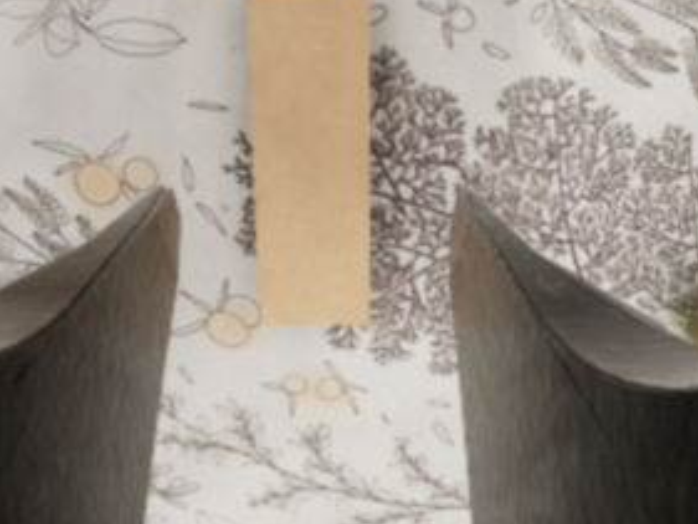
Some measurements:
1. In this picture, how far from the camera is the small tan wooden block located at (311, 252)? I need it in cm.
Depth: 17.6 cm.
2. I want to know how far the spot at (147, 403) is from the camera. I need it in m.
0.128 m from the camera.
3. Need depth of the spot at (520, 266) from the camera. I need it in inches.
I'd say 4.1 in.
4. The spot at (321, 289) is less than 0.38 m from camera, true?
yes
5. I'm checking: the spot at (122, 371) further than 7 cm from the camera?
yes
